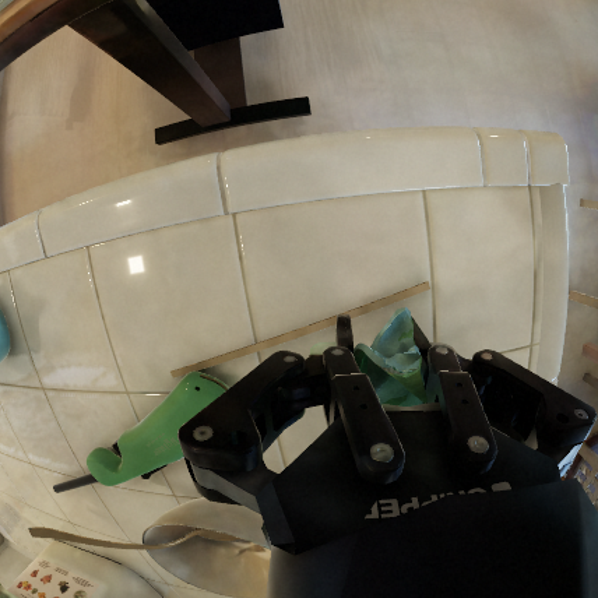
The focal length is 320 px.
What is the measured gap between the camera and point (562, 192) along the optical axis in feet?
0.51

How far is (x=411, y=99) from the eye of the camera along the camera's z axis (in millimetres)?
931

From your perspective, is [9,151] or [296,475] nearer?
[296,475]

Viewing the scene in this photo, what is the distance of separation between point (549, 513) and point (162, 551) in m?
0.29

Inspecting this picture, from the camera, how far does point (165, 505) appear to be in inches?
9.65

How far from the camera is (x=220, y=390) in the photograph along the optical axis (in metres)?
0.19

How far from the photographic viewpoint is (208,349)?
200 mm

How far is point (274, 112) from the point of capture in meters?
0.88

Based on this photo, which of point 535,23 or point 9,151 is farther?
point 9,151

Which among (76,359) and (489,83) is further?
(489,83)

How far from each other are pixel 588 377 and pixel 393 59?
1711 mm

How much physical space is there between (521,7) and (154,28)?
5.161 ft

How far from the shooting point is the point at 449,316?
0.18 meters

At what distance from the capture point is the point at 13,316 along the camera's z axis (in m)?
0.21

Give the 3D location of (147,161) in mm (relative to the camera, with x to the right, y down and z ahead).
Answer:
(-586, -517, 1045)

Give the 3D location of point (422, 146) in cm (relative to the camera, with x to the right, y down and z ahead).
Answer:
(7.0, -8.7, 15.7)

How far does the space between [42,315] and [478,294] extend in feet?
1.08

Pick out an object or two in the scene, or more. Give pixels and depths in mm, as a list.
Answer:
- spoon (217, 537): 222 mm
- green lighter (158, 435): 196 mm
- thin wooden stick (214, 361): 199 mm
